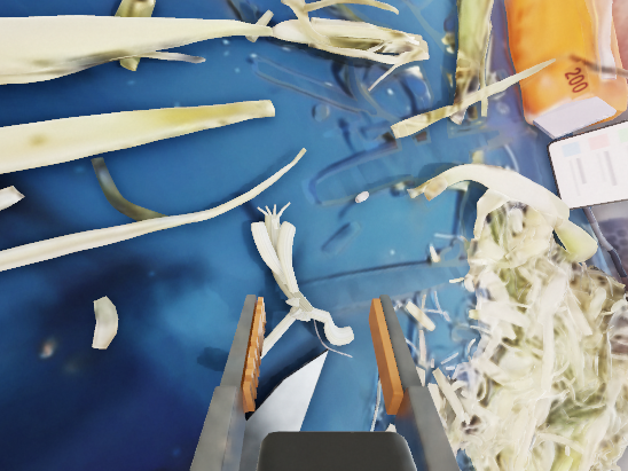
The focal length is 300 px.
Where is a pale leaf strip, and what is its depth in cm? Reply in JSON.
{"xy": [127, 127], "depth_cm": 16.0}
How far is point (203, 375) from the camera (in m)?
0.169
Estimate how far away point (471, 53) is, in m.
0.286
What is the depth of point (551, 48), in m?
0.306
